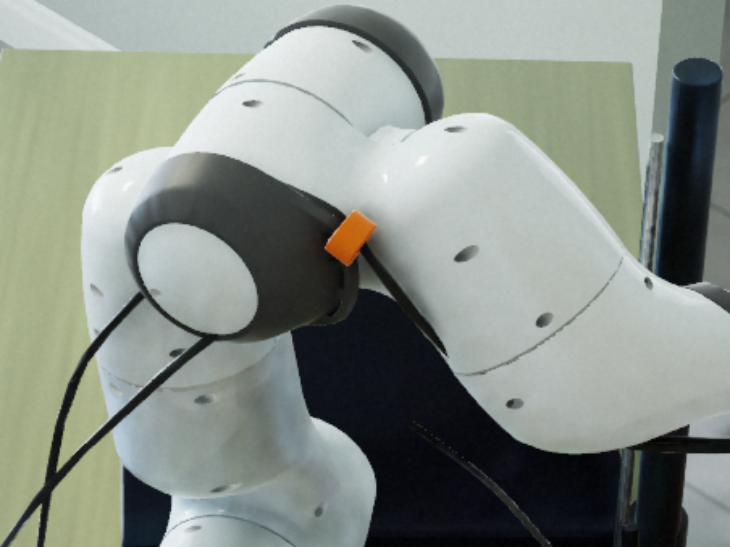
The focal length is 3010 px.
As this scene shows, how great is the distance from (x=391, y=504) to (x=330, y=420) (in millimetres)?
100

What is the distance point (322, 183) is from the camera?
1506 millimetres

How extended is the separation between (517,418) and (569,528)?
0.60 metres

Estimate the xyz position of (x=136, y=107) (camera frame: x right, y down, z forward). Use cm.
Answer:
(-21.6, -15.7, 284.8)

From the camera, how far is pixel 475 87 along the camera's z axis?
2.88 m

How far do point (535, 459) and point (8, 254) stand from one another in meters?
0.68

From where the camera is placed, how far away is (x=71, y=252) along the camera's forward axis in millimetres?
2673

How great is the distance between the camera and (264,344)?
1648mm

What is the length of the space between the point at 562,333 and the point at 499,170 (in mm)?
87

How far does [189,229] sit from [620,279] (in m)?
0.22

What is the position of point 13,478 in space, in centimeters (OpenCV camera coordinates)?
(-28.4, 16.6, 244.0)

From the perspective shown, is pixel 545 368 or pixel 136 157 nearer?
pixel 545 368

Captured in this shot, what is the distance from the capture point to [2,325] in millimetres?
2593

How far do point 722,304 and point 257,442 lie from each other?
0.28 m

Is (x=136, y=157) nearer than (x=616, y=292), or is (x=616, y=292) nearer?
(x=616, y=292)

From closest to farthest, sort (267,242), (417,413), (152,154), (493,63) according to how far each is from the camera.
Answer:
1. (267,242)
2. (152,154)
3. (417,413)
4. (493,63)

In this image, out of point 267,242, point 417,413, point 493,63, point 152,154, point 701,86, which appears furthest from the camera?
point 493,63

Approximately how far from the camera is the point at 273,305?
1498mm

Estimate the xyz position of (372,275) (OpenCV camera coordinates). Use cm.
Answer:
(0.4, 0.1, 152.6)

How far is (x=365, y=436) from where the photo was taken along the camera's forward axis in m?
2.19

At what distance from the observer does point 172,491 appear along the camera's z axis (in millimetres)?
1690

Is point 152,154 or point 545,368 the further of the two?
point 152,154

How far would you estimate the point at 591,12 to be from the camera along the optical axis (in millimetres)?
3440
